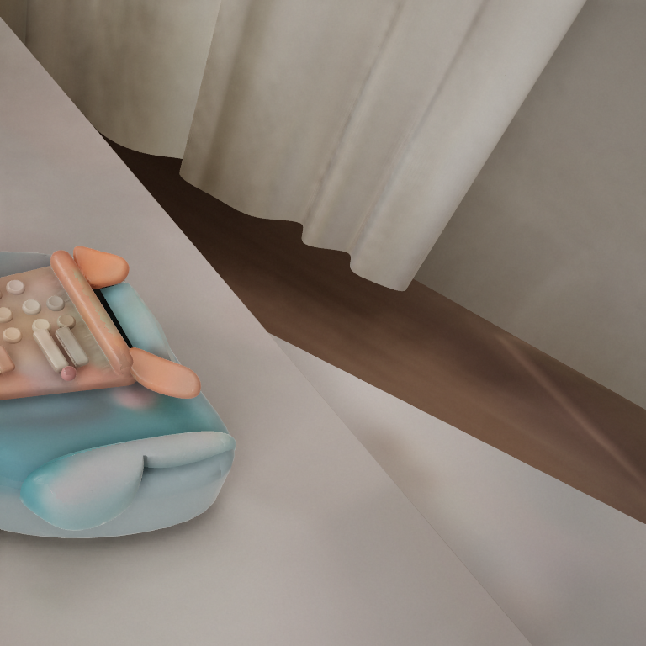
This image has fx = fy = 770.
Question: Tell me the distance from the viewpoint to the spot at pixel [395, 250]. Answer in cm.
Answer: 122.2 cm.

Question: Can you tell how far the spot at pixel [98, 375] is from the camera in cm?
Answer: 41.6 cm.

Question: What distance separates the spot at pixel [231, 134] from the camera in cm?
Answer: 118.7 cm.

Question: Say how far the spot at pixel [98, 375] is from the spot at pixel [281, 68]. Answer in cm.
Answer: 77.0 cm.

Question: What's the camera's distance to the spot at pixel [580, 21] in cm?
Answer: 119.6 cm.

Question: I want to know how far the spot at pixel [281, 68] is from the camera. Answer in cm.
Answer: 108.0 cm.

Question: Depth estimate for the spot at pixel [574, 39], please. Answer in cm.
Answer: 121.7 cm.

